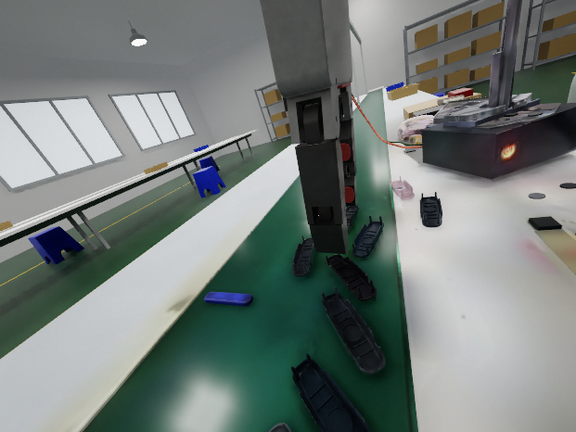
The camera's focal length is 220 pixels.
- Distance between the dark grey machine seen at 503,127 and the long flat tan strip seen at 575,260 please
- ~9.2 inches
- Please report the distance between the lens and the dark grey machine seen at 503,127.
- ~13.3 inches
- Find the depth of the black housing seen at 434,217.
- ~12.7 inches
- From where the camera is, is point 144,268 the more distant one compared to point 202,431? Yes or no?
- Yes
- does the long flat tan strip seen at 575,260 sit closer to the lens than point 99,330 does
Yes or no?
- Yes
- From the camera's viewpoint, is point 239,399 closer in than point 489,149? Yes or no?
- Yes
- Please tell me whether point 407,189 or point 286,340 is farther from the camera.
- Point 407,189
